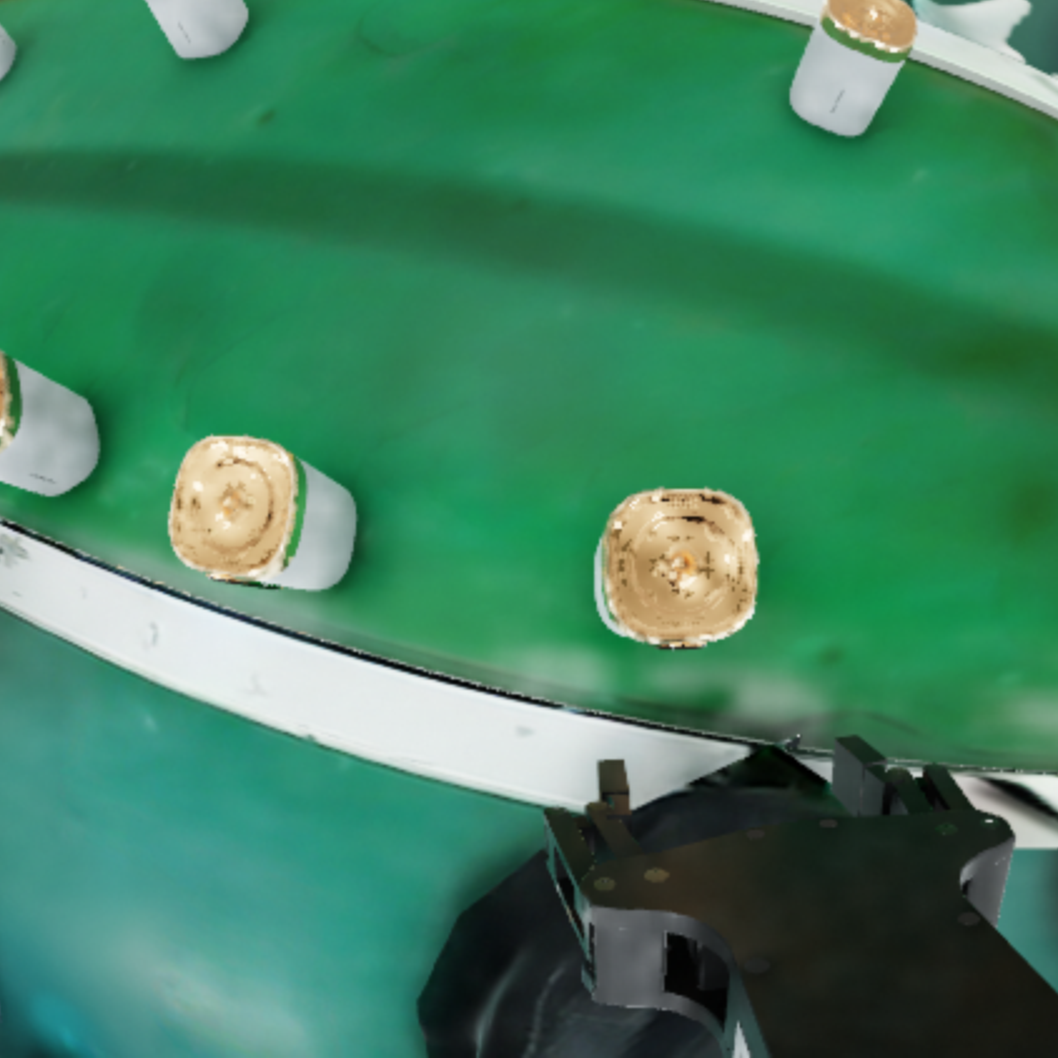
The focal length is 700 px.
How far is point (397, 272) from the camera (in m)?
0.320
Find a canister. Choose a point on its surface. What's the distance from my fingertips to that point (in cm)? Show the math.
Where the fingertips would meet: pixel (734, 782), depth ~ 17.8 cm
Canister: pixel (673, 547), depth ~ 21.9 cm
Ahead = object depth - fingertip depth = 21.9 - 17.8 = 4.1 cm
Right of the fingertips ~ -1.4 cm
Down from the fingertips ~ -6.2 cm
Distance = sqrt(ahead**2 + right**2 + down**2) = sqrt(4.1**2 + (-1.4)**2 + (-6.2)**2) = 7.6 cm
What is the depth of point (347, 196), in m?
0.330
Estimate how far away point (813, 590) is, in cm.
29.0
